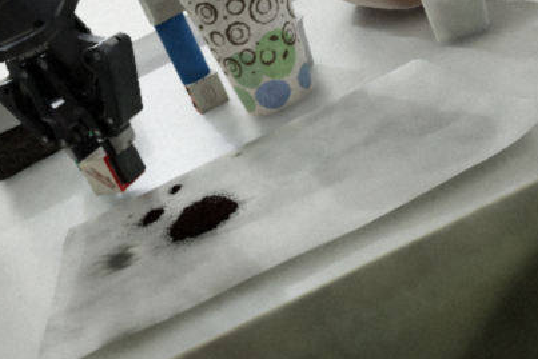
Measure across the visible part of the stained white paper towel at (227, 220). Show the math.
True span ≈ 27.7 cm
Opposite edges: (49, 308), (493, 90)
Span in pixels = √((493 − 49)² + (308 − 90)²) = 495 px
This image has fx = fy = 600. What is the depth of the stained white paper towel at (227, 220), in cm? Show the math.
Depth = focal length × true span ÷ span in pixels = 600 × 27.7 ÷ 495 = 33.6 cm
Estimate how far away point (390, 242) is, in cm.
26.4
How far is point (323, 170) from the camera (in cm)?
34.9
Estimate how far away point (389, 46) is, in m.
0.497
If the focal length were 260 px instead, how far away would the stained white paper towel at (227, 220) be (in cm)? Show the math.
Depth = focal length × true span ÷ span in pixels = 260 × 27.7 ÷ 495 = 14.5 cm
